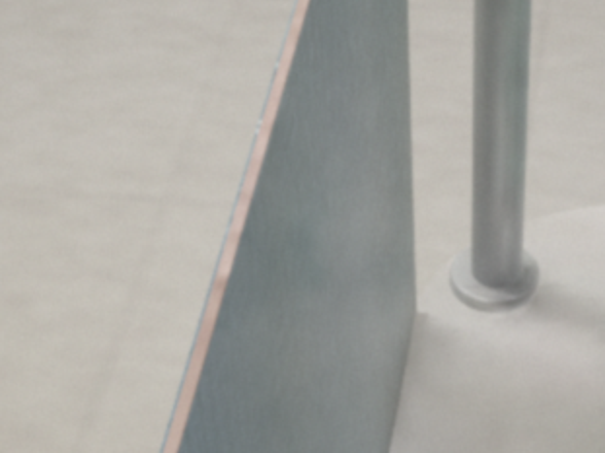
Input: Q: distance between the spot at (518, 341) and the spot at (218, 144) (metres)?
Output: 0.89 m
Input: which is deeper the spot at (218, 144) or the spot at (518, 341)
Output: the spot at (218, 144)
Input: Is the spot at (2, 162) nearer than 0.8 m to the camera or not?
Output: no
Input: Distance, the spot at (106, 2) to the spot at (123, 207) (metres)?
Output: 0.31 m
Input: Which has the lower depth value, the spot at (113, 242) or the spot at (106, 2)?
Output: the spot at (113, 242)
